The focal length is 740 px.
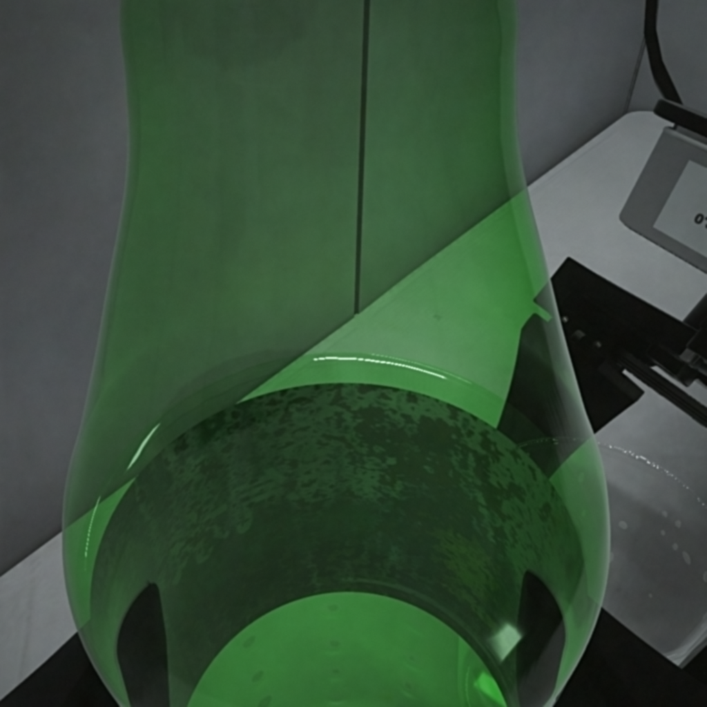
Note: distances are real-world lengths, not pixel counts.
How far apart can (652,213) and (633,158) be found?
481mm

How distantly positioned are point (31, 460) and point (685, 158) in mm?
250

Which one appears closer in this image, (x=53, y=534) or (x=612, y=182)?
(x=53, y=534)

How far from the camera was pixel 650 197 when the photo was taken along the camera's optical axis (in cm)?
15.9

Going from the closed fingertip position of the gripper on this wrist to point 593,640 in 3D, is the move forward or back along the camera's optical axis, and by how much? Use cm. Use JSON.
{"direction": "back", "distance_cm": 2.6}

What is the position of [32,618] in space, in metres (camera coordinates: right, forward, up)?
(-0.125, 0.289, -0.103)

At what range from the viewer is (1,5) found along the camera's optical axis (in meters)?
0.208

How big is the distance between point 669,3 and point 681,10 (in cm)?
1.2

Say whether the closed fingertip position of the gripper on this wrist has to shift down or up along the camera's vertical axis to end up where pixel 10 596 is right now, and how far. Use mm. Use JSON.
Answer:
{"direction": "down", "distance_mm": 53}

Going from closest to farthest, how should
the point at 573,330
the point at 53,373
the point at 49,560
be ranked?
the point at 573,330, the point at 53,373, the point at 49,560

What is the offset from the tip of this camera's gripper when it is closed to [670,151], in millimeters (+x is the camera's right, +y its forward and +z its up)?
(68, 38, 85)

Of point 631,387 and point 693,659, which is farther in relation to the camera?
point 631,387

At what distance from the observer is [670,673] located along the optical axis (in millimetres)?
85

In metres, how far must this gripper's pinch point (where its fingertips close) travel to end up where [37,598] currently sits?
0.222

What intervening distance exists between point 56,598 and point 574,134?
51.0 cm

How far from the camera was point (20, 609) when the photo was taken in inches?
11.47

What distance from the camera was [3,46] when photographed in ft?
0.701

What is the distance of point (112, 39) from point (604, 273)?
0.335 meters

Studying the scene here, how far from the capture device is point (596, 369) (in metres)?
0.232

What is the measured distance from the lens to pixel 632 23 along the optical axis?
0.605 m

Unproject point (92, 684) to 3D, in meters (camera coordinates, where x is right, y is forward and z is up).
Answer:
(-0.030, 0.086, -0.038)

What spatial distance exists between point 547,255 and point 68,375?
319 millimetres

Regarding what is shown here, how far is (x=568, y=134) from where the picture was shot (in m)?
0.594

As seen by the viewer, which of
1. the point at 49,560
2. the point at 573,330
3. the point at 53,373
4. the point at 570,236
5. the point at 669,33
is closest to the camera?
the point at 573,330

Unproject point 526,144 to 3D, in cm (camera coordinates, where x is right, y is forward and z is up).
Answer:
(12.4, 53.4, 15.0)

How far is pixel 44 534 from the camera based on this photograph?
1.026 feet
